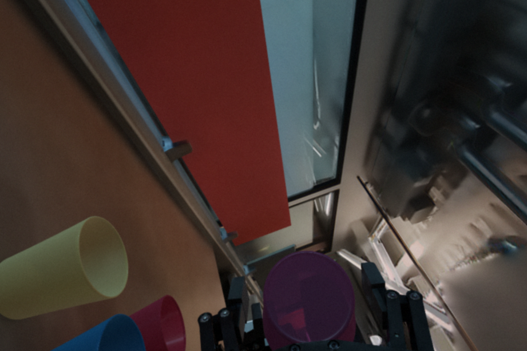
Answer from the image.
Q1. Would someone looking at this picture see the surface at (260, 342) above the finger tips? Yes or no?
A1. No.

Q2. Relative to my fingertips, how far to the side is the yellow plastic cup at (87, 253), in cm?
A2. left: 21.2

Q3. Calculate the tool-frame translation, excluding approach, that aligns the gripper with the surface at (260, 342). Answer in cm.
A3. left: 2.8 / down: 8.4

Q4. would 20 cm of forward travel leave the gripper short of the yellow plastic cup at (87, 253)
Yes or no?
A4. No.

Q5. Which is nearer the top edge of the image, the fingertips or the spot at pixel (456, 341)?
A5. The fingertips.

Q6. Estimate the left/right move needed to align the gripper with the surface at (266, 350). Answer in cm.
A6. left: 2.4

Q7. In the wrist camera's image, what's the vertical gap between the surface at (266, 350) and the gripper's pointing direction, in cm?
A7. down: 11.1

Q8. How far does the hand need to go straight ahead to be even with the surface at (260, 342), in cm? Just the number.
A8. 3.0

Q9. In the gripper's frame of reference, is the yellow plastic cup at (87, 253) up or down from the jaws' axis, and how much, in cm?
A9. down: 5.5

